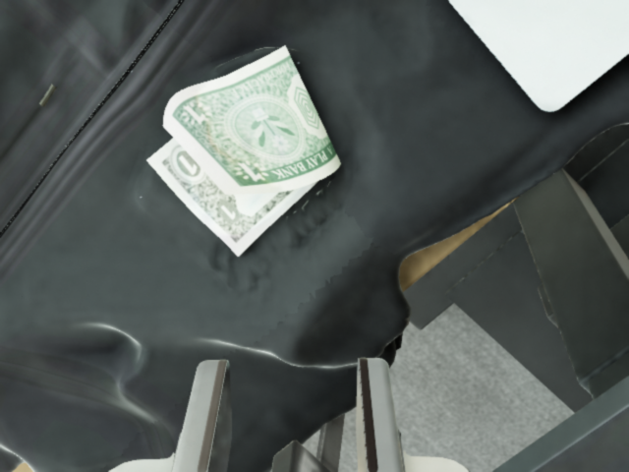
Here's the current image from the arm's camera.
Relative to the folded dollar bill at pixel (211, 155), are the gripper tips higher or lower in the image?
Lower
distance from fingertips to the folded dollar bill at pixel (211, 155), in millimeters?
203
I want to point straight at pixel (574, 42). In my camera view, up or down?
up
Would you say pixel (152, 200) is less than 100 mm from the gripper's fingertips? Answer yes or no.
No
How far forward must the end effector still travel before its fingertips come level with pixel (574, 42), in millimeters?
211
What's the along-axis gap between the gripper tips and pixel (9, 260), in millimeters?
246
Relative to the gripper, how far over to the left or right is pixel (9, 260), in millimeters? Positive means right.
-169
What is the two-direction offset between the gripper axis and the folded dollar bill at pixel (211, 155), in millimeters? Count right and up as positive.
(-43, -19)
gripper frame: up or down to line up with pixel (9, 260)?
down
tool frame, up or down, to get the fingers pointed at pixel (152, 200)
down
